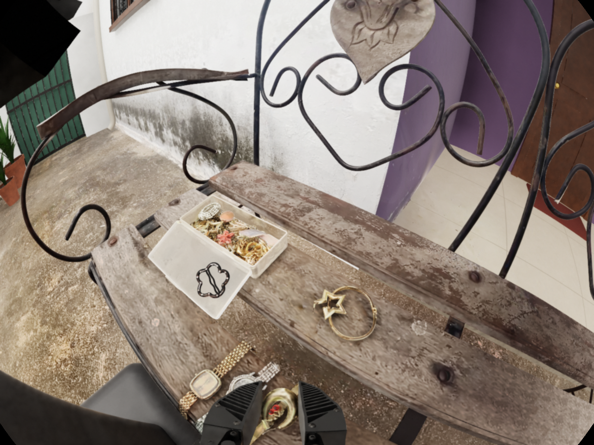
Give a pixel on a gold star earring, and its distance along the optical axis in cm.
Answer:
(341, 310), 25.7 cm

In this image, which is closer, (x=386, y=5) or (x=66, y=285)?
(x=386, y=5)

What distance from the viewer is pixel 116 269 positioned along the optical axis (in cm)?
29.8

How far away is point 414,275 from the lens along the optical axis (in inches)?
11.80

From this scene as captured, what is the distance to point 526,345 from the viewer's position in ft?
0.67

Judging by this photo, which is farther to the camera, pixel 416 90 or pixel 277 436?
pixel 416 90

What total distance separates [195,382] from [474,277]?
1.239ft

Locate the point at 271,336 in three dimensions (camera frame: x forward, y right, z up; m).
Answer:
(0.691, -0.078, -0.346)

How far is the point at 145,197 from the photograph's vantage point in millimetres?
1237

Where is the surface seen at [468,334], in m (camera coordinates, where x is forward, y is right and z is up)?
(0.652, 0.596, -0.391)

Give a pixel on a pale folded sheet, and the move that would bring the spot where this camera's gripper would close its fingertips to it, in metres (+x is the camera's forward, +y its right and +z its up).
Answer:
(255,232), offset (0.176, -0.043, 0.116)

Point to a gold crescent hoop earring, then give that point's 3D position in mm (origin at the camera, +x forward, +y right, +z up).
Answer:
(293, 404), at (149, -3, -136)

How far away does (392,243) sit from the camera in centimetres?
34.4

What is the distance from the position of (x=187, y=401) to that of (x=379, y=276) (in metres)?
0.28

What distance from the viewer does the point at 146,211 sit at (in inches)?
45.05

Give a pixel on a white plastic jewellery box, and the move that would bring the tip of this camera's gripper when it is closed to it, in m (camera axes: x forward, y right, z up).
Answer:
(181,239), offset (0.169, -0.151, 0.107)

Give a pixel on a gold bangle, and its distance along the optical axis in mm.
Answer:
(374, 314), 257 mm

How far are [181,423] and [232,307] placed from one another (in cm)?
46.9

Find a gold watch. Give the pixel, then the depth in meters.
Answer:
(205, 388), 0.192 meters

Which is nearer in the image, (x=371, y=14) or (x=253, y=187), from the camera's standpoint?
(x=371, y=14)

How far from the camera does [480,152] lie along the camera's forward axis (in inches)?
10.45

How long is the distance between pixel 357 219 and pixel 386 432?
0.58 metres

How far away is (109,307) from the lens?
27.4 cm
